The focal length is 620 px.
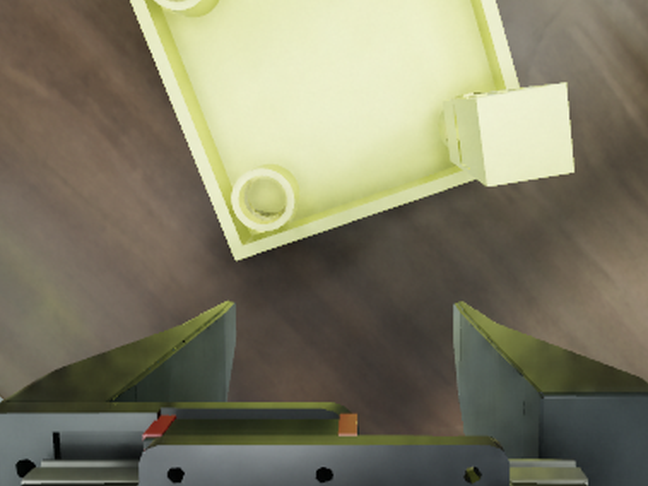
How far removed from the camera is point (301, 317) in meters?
0.361

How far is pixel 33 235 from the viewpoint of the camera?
0.363m

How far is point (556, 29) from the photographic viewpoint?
1.041ft

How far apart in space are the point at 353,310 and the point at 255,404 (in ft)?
0.858

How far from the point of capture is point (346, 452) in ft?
0.272

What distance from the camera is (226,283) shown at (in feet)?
1.182

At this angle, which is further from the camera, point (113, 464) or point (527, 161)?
point (527, 161)

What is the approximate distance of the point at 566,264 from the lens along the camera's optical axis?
0.343 meters

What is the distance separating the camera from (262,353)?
0.368 metres

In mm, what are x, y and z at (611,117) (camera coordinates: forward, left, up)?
(324, -154, 67)

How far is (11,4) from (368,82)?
19.0 cm

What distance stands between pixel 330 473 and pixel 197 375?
0.066m

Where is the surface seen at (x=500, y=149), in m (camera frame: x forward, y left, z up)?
(0.207, -0.060, 0.031)

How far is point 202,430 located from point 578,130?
0.294m

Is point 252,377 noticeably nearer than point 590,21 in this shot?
No

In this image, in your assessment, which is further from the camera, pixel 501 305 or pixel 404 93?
pixel 501 305

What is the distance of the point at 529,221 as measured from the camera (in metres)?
0.339
